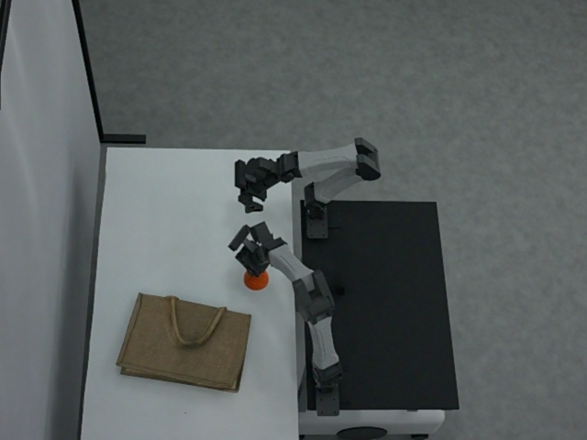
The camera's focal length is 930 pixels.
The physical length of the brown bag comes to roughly 1.3 feet.
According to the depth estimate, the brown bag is 9.8 feet from the camera.
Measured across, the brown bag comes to 0.9 feet.
